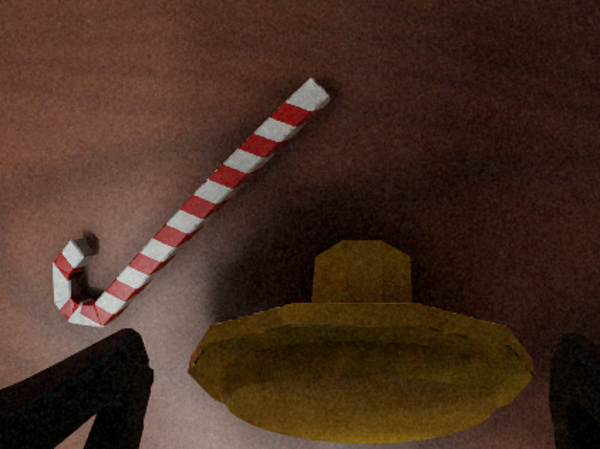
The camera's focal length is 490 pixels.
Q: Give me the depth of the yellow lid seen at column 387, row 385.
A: 7.4 cm.
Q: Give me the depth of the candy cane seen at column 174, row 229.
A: 12.3 cm.
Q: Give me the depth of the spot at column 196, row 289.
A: 13.1 cm.
